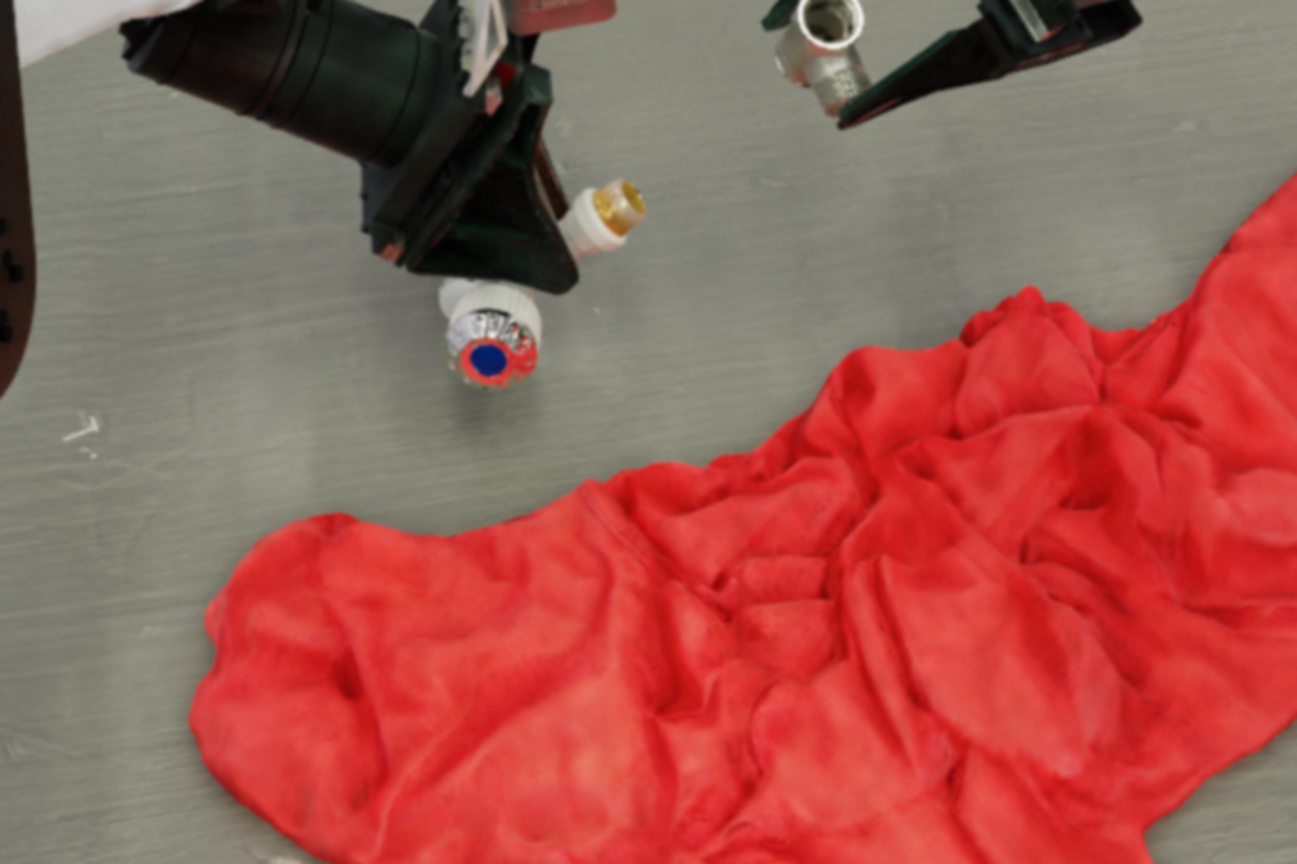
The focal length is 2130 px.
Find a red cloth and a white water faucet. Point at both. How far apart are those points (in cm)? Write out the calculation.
Red cloth: pixel (916, 571), depth ~ 84.3 cm
White water faucet: pixel (507, 324), depth ~ 86.5 cm
Gap in the image plane ~ 19.2 cm
Depth gap = 86.5 - 84.3 = 2.2 cm
Straight-line distance = sqrt(gap in the image plane**2 + depth gap**2) = sqrt(19.2**2 + 2.2**2) = 19.3 cm
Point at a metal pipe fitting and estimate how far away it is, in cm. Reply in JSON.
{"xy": [806, 67], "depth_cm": 79.7}
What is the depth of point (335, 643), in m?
0.829
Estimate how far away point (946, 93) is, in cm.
107.4
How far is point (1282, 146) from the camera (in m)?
1.049
